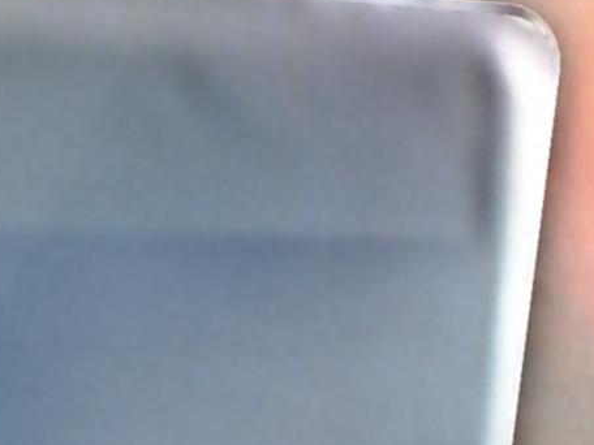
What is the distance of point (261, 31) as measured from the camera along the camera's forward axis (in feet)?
0.224

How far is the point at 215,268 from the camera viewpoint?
0.071 m

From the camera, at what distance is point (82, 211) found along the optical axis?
0.222ft

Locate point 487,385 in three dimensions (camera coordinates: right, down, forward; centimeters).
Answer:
(2.2, 2.0, 7.7)

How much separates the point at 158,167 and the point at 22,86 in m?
0.017

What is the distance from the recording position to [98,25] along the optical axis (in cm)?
6.6

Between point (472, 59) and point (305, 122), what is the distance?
1.9cm

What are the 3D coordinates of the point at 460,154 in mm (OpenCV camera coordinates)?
(17, -7, 73)

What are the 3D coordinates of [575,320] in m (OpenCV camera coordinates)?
(0.037, 0.014, 0.091)

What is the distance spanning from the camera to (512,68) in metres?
0.073

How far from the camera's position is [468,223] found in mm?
74

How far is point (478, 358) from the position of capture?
0.251 ft

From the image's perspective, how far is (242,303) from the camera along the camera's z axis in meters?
0.071

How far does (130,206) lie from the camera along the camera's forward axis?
0.068 metres

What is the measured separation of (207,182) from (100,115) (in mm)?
14
